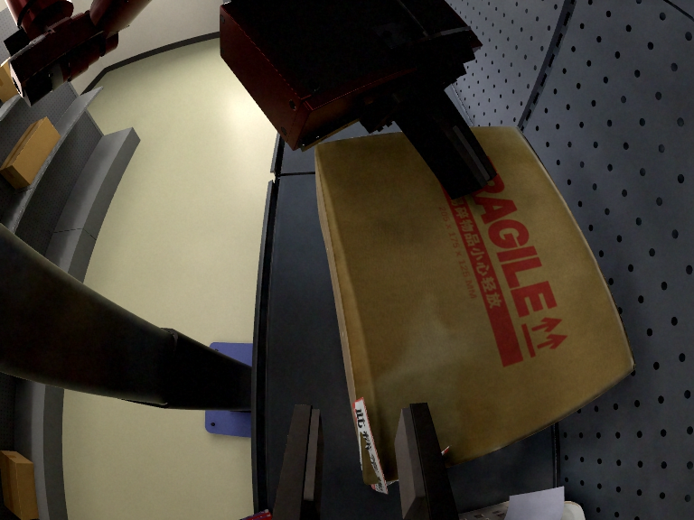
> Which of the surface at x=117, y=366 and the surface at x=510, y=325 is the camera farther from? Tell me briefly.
That would be the surface at x=117, y=366.
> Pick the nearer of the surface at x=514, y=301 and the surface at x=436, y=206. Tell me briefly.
That's the surface at x=514, y=301.
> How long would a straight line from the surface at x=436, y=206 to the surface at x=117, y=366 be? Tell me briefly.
They're about 479 mm apart.
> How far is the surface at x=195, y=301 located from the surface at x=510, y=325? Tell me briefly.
Estimated: 1507 mm.
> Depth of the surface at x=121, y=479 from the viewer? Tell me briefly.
That's 937 mm.
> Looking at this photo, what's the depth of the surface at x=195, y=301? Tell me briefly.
The camera is 1382 mm from the surface at x=195, y=301.
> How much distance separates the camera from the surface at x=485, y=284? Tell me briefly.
The camera is 155 mm from the surface at x=485, y=284.
